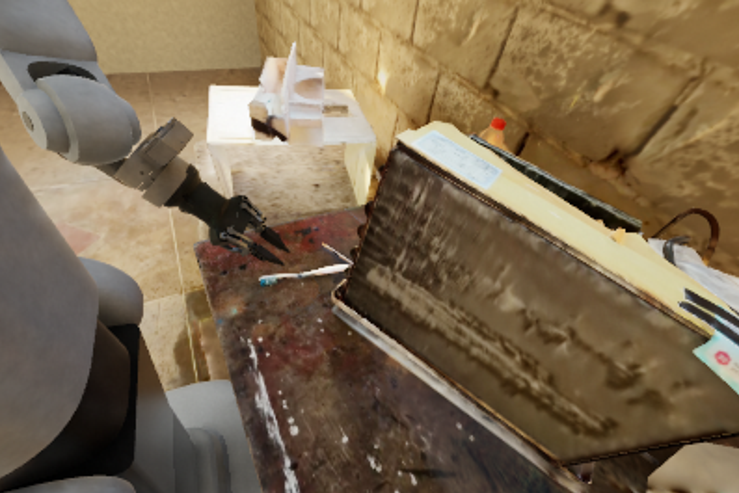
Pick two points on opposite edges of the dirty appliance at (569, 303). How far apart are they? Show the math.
Physical span: about 39.5 cm
Opposite edges: (487, 416), (634, 215)
Span in the image = sqrt((634 - 487)^2 + (416 - 215)^2) = 249 px
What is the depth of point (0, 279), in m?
0.153
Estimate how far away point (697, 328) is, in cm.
24.8
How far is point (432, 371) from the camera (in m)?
0.467
